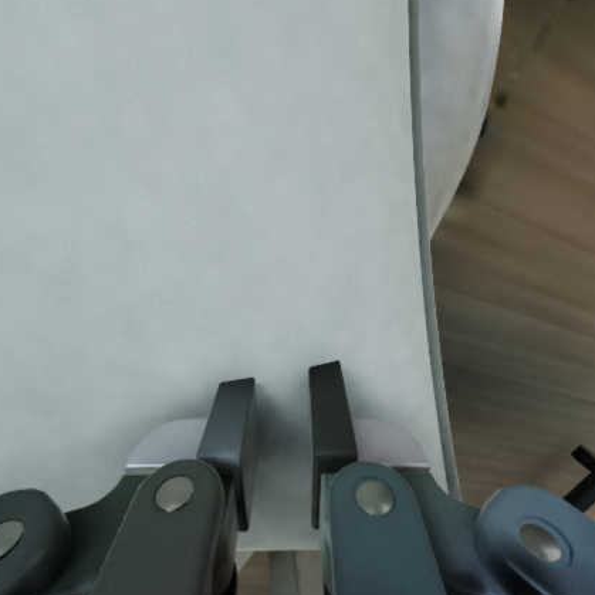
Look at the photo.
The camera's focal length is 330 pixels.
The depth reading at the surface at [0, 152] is 0.05 meters.
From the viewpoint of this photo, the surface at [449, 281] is 0.78 meters away.
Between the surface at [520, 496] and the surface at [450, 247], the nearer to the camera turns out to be the surface at [520, 496].
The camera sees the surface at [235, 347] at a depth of 0.07 meters.
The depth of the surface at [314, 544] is 0.10 meters.
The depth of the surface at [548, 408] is 0.99 meters.
